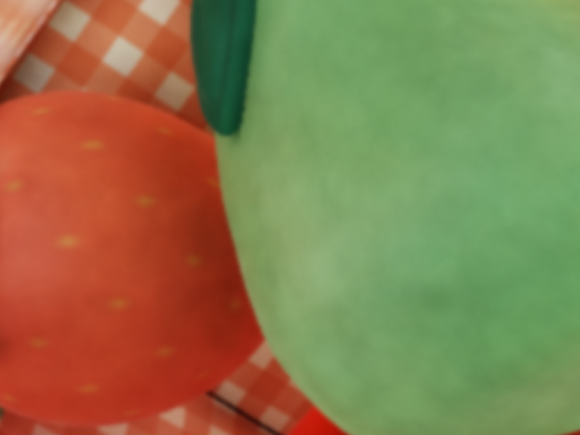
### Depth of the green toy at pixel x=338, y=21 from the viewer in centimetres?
13.8 cm.

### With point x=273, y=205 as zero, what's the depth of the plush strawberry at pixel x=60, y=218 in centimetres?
3.2 cm.

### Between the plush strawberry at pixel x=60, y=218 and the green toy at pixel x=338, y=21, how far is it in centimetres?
5.5 cm.

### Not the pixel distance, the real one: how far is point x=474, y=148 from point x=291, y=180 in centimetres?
2.3 cm.

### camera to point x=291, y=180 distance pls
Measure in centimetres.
14.1 cm.

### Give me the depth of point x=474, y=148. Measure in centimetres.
12.8 cm.

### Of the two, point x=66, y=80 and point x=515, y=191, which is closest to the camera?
Point x=515, y=191.

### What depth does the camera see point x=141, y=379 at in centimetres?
18.2 cm.

